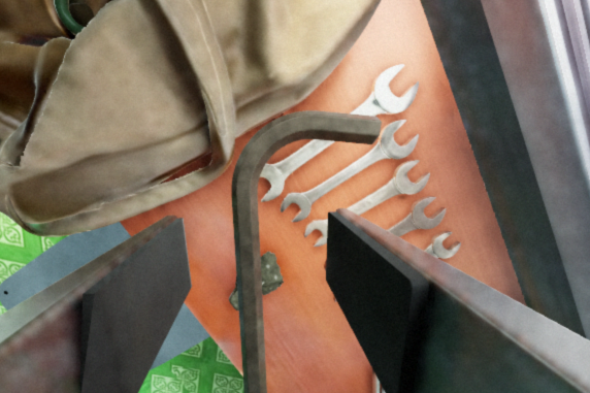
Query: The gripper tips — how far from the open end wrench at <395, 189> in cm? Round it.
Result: 21 cm.
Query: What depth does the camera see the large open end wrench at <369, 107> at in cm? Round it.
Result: 23 cm.
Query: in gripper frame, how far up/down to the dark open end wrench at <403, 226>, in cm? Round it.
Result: 4 cm down.
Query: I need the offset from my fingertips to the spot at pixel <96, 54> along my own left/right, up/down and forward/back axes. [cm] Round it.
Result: 9 cm left / 9 cm up / 7 cm forward.
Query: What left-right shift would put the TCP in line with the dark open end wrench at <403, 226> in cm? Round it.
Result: 15 cm right.
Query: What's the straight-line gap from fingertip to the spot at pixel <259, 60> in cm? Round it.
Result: 13 cm.
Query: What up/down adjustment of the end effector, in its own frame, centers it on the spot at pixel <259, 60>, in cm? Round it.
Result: 9 cm up.
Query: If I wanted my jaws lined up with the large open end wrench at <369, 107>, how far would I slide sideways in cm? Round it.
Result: 10 cm right.
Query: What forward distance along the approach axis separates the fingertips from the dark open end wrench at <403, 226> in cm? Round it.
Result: 16 cm.
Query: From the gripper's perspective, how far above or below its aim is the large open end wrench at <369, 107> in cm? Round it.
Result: 8 cm up.
